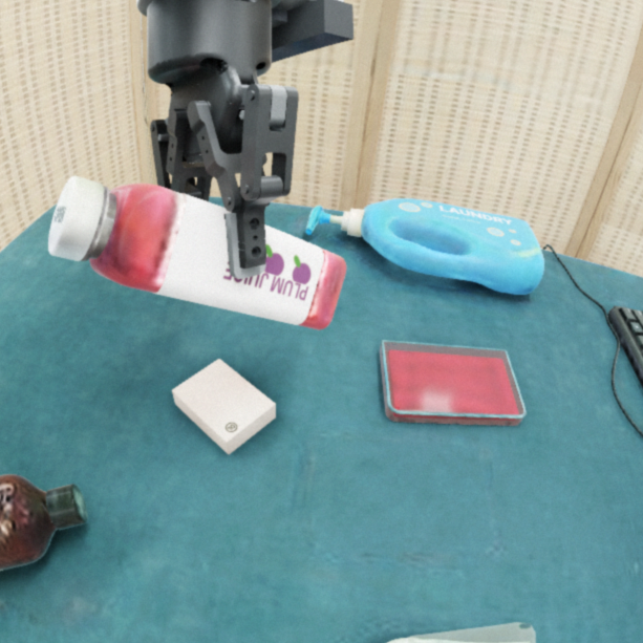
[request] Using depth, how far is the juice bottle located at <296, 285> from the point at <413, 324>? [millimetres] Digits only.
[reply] 214
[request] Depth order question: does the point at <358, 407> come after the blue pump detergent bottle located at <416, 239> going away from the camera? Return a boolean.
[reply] false
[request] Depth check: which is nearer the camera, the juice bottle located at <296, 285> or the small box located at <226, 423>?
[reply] juice bottle
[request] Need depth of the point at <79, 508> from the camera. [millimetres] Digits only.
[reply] 254
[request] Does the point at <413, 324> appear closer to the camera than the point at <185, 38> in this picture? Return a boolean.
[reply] false
